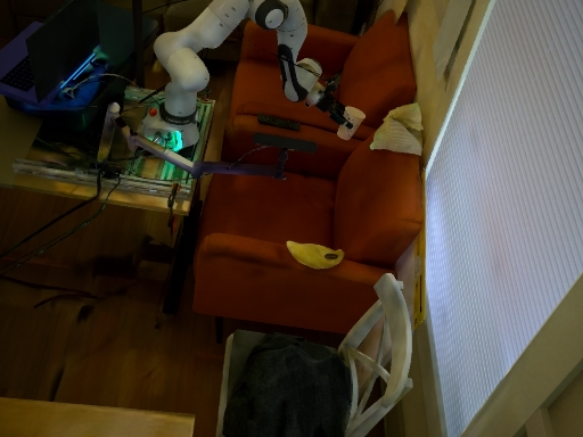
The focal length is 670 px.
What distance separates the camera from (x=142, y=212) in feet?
10.802

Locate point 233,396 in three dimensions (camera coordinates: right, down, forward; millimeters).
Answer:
(-183, 567, 2147)

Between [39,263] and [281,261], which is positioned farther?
[39,263]

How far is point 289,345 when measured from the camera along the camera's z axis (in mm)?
2275

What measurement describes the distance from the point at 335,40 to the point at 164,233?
4.070ft

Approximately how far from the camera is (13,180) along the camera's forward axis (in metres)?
2.326

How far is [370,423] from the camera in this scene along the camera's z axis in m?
2.001

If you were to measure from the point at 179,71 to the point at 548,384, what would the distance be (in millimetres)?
1434

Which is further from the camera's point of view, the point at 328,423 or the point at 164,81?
the point at 164,81

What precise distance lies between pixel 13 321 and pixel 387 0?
225.1 cm

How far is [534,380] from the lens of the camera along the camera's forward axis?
146.4 cm

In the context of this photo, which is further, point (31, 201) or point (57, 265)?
point (31, 201)

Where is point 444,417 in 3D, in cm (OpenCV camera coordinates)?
(46.8, 60.7, 206.1)

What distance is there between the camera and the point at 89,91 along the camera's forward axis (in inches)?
94.52

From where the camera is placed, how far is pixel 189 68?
7.079 feet

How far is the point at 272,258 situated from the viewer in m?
2.339

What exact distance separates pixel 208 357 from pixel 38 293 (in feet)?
2.637

